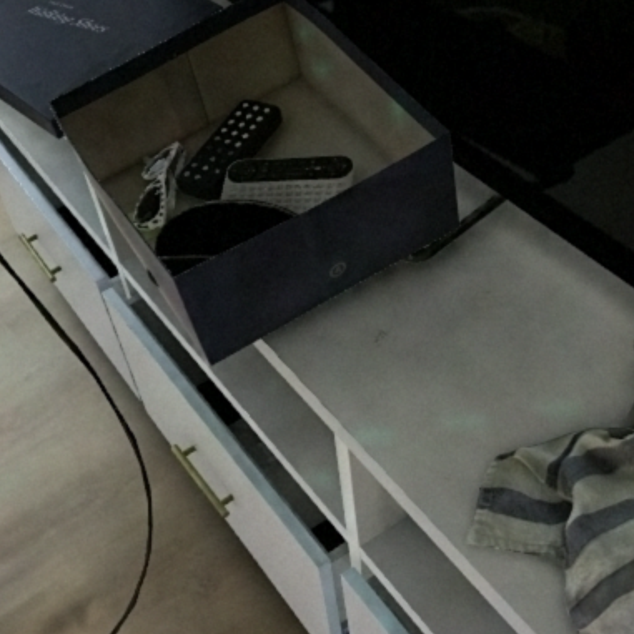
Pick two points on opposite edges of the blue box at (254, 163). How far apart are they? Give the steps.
Actual span ≈ 28.5 cm
Edge pixels: (125, 236), (397, 84)
Apparent span = √((397 - 125)² + (236 - 84)²) = 312 px
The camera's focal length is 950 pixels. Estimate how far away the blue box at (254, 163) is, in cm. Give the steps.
Depth = focal length × actual span / apparent span = 950 × 28.5 / 312 = 86.8 cm
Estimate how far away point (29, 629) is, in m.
1.37
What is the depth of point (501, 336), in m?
0.82
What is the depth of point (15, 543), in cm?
146.3
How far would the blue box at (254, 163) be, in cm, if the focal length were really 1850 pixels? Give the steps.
Depth = focal length × actual span / apparent span = 1850 × 28.5 / 312 = 169.0 cm
